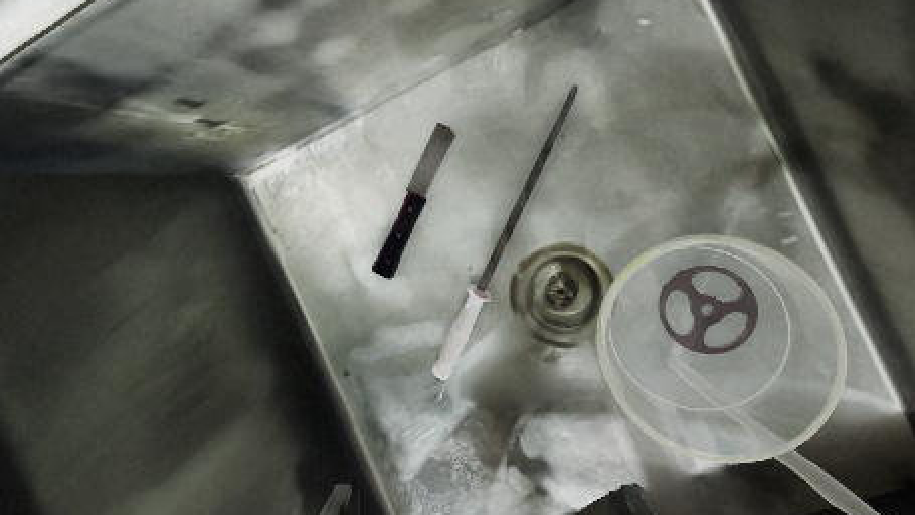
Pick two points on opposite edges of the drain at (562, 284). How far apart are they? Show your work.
Actual size ≈ 12.2 cm
Endpoints: (545, 337), (576, 243)
Size in the image = sqrt((576 - 545)^2 + (337 - 243)^2) = 99 px
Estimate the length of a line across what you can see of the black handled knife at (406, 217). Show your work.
Actual size ≈ 19.8 cm
Endpoints: (381, 275), (447, 126)
Size in the image = sqrt((447 - 381)^2 + (275 - 126)^2) = 163 px
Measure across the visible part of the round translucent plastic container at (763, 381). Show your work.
Actual size ≈ 22.5 cm
Endpoints: (721, 235), (721, 462)
Size in the image = 462 - 235 = 227 px
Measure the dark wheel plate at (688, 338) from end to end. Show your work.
Actual size ≈ 9.7 cm
Endpoints: (675, 341), (739, 277)
Size in the image = sqrt((739 - 675)^2 + (341 - 277)^2) = 91 px
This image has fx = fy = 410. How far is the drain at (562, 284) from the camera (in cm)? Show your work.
Distance = focal length * actual size / size in the image = 410 * 12.2 / 99 = 50.5 cm
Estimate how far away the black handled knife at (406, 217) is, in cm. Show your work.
Distance = focal length * actual size / size in the image = 410 * 19.8 / 163 = 49.8 cm
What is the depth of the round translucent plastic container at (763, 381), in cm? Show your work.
Distance = focal length * actual size / size in the image = 410 * 22.5 / 227 = 40.6 cm
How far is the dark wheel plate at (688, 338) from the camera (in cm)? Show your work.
Distance = focal length * actual size / size in the image = 410 * 9.7 / 91 = 43.7 cm
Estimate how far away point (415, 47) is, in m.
0.42
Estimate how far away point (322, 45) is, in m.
0.34
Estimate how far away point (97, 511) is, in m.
0.27
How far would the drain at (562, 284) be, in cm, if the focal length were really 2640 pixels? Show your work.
Distance = focal length * actual size / size in the image = 2640 * 12.2 / 99 = 325.3 cm
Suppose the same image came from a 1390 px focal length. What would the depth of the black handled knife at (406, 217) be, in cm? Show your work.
Distance = focal length * actual size / size in the image = 1390 * 19.8 / 163 = 168.8 cm
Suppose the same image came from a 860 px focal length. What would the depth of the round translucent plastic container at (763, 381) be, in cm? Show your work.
Distance = focal length * actual size / size in the image = 860 * 22.5 / 227 = 85.2 cm
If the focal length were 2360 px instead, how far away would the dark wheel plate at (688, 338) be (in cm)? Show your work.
Distance = focal length * actual size / size in the image = 2360 * 9.7 / 91 = 251.6 cm
